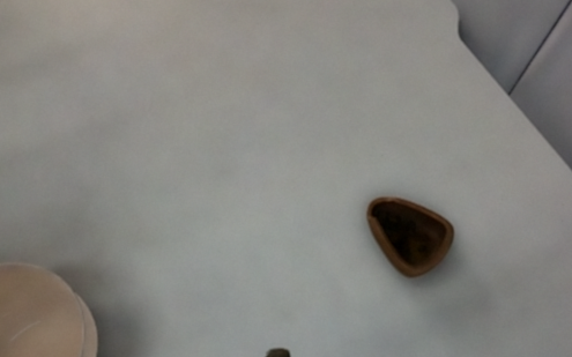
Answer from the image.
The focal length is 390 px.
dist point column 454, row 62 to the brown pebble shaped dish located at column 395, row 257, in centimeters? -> Approximately 29.5 centimeters.
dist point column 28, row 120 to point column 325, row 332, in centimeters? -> Approximately 43.3 centimeters.
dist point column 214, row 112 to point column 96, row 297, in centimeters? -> Approximately 25.0 centimeters.
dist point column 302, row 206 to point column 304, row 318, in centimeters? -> Approximately 12.6 centimeters.
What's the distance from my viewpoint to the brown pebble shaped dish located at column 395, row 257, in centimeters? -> Approximately 37.2 centimeters.
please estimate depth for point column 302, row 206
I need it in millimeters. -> Approximately 438 millimeters.
